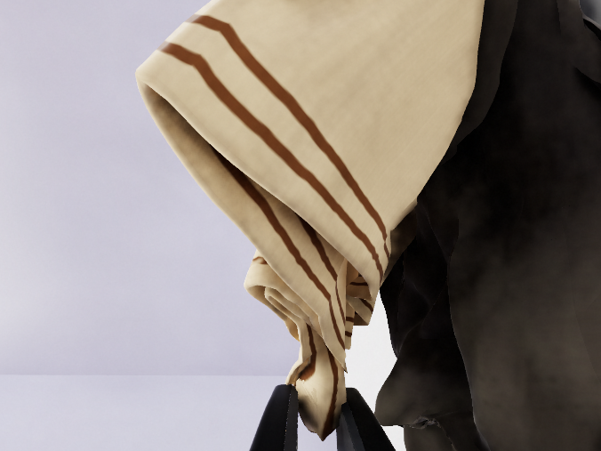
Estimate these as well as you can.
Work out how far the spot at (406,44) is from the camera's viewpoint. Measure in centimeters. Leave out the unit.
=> 3.7
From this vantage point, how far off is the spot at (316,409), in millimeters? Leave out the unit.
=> 72
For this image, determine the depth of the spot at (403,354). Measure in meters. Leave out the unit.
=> 0.104
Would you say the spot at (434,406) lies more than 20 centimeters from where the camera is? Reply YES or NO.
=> NO
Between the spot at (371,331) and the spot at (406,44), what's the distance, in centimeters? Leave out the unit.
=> 24.7
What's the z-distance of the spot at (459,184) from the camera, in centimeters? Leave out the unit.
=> 7.9
